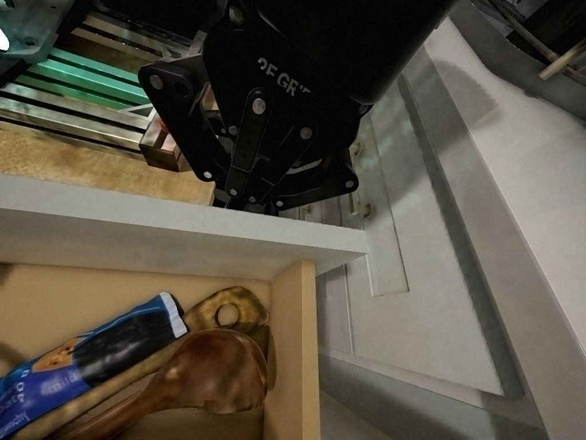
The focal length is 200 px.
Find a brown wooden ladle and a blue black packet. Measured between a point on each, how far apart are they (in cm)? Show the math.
Brown wooden ladle: at (221, 370), depth ≈ 20.4 cm
Blue black packet: at (91, 354), depth ≈ 17.6 cm
Gap in the image plane ≈ 10.8 cm
Depth gap = 20.4 - 17.6 = 2.8 cm
Straight-line distance = √(gap in the image plane² + depth gap²) = √(10.8² + 2.8²) = 11.2 cm
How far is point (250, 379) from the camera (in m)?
0.189
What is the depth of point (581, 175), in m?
0.216
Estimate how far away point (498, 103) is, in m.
0.232
